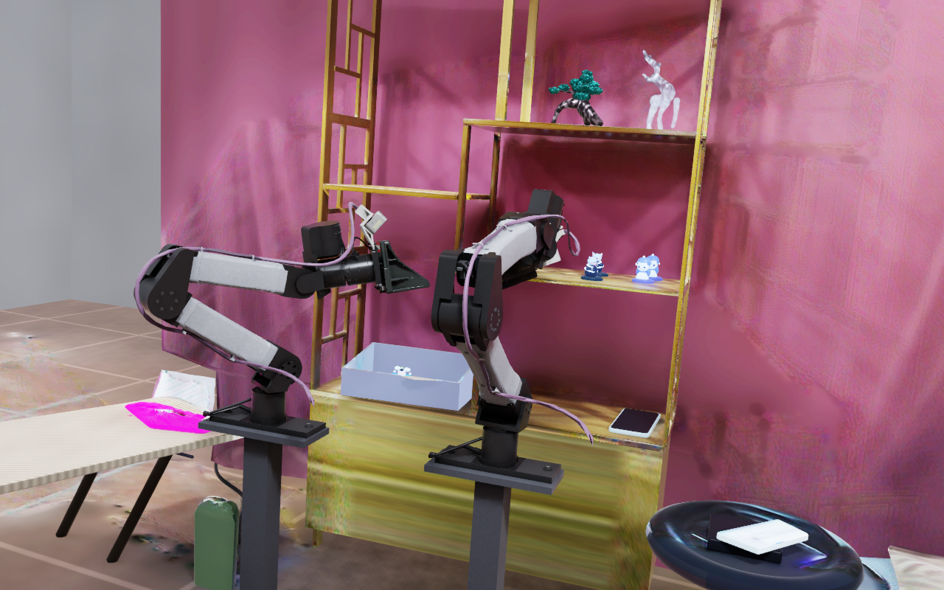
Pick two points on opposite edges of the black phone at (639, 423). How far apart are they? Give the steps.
Actual span ~ 8.4 cm
Edge pixels: (615, 419), (655, 426)
Span in the image = sqrt((655 - 615)**2 + (426 - 419)**2) = 41 px
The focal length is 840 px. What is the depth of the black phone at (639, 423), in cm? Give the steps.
Distance from the camera = focal length * actual span / span in the image = 840 * 8.4 / 41 = 172.1 cm
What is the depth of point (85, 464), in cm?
145.3
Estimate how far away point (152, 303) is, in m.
1.39
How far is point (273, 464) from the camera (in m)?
1.59
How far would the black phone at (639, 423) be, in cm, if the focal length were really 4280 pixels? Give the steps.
Distance from the camera = focal length * actual span / span in the image = 4280 * 8.4 / 41 = 876.9 cm
